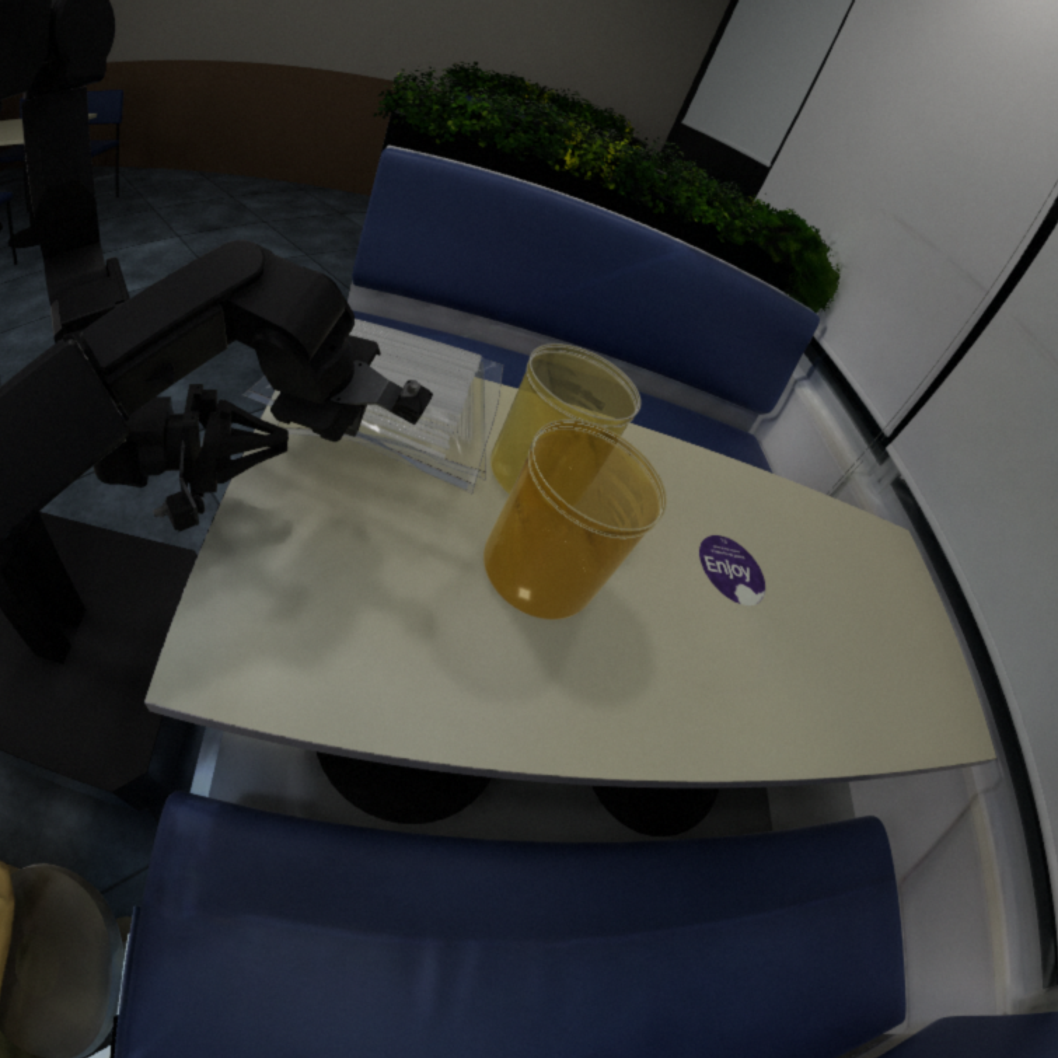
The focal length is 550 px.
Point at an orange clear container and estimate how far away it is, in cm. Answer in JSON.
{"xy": [552, 551], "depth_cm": 50.9}
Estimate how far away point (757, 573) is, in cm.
75.5
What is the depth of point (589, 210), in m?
1.268
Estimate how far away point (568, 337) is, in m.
1.514
